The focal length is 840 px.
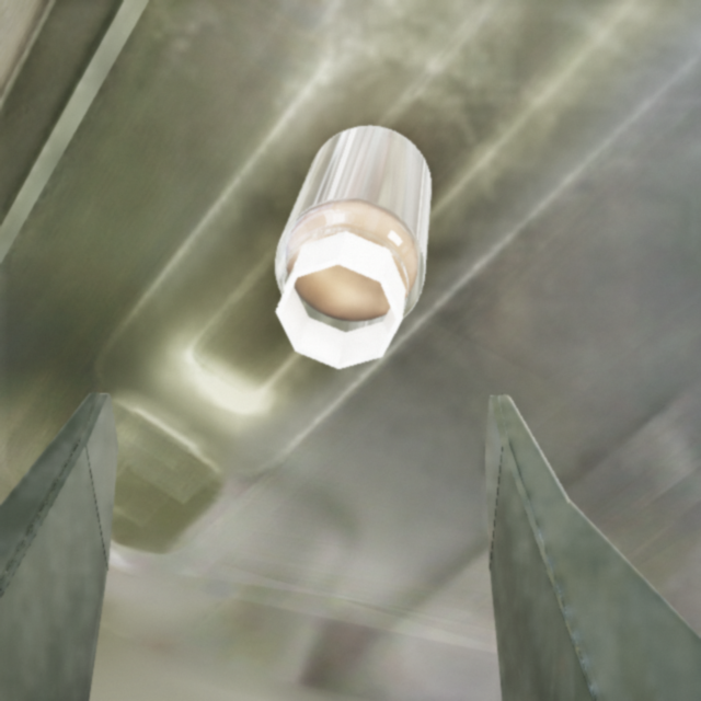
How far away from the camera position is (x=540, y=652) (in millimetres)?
104

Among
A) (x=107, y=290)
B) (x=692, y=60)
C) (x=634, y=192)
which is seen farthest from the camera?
(x=107, y=290)

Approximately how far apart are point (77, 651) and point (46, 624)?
0.046 ft

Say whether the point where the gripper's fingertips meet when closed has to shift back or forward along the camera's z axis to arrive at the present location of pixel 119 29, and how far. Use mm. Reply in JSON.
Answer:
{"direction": "forward", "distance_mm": 104}

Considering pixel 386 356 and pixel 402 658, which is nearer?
pixel 386 356

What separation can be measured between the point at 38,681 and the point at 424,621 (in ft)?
1.011

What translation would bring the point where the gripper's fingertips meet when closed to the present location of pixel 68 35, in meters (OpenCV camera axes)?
(-0.070, -0.106, 0.091)

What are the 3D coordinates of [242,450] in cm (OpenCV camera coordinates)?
(-4.5, 4.2, 35.2)

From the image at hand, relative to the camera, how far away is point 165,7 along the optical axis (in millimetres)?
260

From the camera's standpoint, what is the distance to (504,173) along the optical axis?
0.276m

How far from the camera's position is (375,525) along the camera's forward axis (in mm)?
366

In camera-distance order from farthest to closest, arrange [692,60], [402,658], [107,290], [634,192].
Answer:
[402,658]
[107,290]
[634,192]
[692,60]

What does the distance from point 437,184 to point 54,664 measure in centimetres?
20.5

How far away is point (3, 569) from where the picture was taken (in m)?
0.101

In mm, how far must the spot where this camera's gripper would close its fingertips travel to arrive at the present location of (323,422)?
197

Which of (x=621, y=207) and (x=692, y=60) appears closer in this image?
(x=692, y=60)

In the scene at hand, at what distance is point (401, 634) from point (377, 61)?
266 mm

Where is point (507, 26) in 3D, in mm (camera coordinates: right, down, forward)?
(47, -97, 252)

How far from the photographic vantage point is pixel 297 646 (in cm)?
41.6

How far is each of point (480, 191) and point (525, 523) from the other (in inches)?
7.38

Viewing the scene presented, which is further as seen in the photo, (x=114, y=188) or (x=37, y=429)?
(x=37, y=429)

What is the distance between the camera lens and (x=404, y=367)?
0.321 meters

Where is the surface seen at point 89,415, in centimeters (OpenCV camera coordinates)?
(-4.0, 1.0, 12.9)

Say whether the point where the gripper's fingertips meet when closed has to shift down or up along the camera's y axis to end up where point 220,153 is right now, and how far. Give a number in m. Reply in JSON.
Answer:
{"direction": "up", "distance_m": 0.085}

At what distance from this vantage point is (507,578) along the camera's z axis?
0.400 ft

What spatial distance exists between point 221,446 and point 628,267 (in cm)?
17.5

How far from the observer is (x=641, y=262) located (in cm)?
28.8
